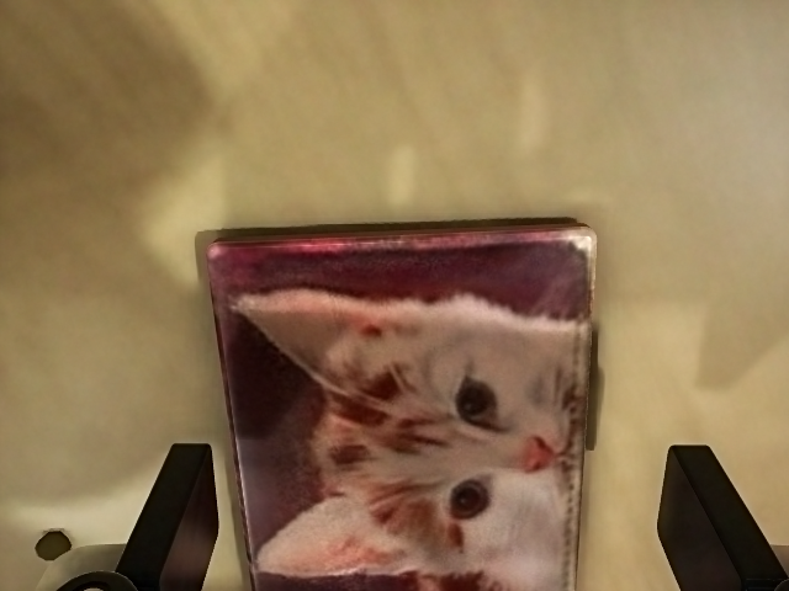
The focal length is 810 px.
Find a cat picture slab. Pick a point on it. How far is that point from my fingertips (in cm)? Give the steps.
Where the fingertips would meet: pixel (435, 450), depth: about 16.9 cm
Cat picture slab: pixel (465, 411), depth: about 16.8 cm
Ahead = object depth - fingertip depth = 16.8 - 16.9 = -0.1 cm
Right of the fingertips: about 0.6 cm
Down from the fingertips: about -0.8 cm
Straight-line distance = sqrt(ahead^2 + right^2 + down^2) = sqrt((-0.1)^2 + 0.6^2 + (-0.8)^2) = 1.0 cm
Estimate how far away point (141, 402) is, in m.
0.176
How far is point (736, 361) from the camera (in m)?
0.173
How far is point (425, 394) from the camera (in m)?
0.166
